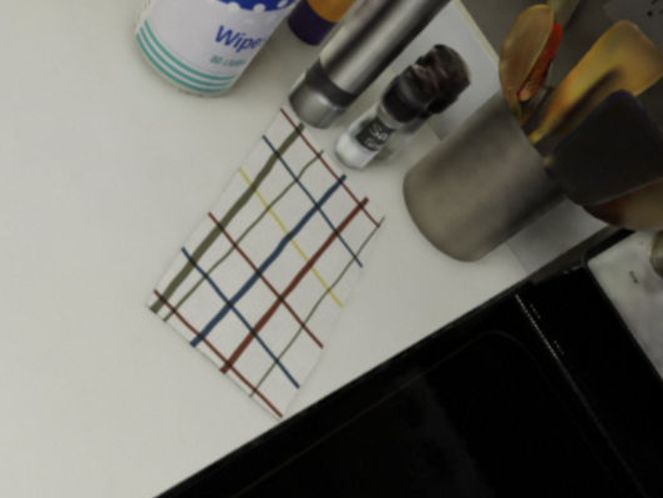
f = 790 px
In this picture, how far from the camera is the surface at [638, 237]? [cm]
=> 71.7 cm.
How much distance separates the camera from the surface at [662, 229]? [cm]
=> 68.3 cm.
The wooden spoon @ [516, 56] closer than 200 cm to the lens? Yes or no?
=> Yes.
